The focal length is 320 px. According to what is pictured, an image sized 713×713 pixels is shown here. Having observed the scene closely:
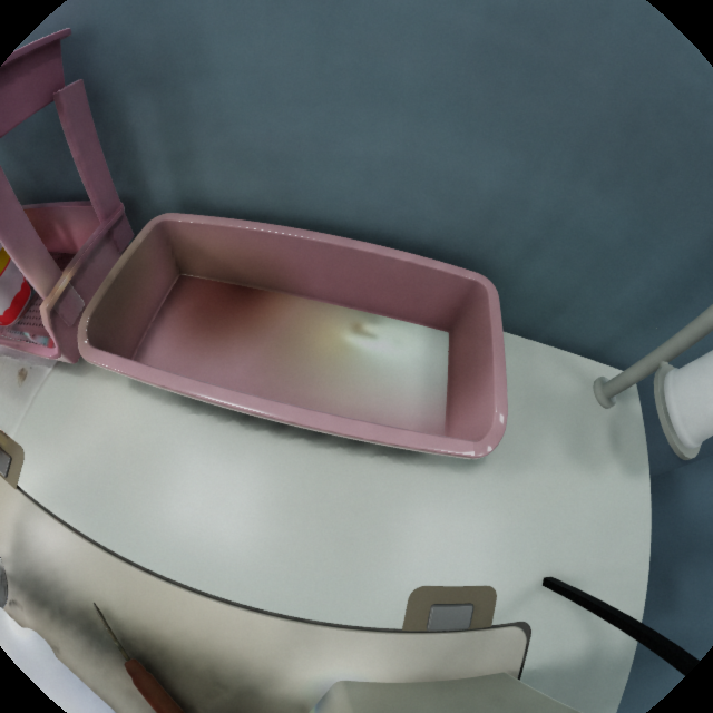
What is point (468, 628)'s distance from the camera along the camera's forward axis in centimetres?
13.8

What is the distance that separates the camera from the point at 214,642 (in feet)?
0.381

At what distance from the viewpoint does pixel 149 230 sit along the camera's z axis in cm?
17.6

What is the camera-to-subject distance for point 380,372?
0.210 m

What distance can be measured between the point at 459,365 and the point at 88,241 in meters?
0.277

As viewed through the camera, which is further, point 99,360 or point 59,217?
point 59,217

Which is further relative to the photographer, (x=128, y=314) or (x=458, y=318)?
(x=458, y=318)

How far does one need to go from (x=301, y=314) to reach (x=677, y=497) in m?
1.290

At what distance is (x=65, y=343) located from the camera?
16.0cm

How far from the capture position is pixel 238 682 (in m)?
0.104

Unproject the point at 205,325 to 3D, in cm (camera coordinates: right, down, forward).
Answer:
(-10.7, -2.2, 20.7)

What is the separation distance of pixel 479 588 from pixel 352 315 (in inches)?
8.20

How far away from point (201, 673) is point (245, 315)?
0.244 m

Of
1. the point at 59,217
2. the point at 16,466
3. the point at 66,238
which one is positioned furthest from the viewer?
the point at 66,238

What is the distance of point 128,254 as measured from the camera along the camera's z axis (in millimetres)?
163

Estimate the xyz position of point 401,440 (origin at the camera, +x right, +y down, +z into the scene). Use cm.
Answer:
(2.1, 3.9, 14.3)

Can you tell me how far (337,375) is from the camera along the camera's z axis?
20.4cm
